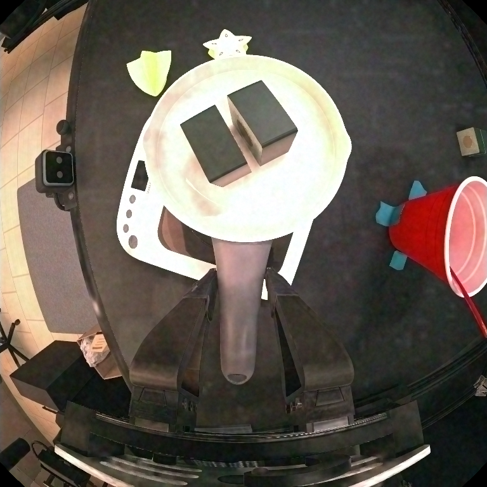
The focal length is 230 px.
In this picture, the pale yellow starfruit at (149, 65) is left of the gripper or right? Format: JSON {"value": "left"}
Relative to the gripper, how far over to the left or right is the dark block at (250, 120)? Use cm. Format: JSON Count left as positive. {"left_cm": -0.5}
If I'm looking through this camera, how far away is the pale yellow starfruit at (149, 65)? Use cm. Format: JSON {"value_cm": 16.3}
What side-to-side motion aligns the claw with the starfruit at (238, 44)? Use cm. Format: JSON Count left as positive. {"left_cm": 0.4}
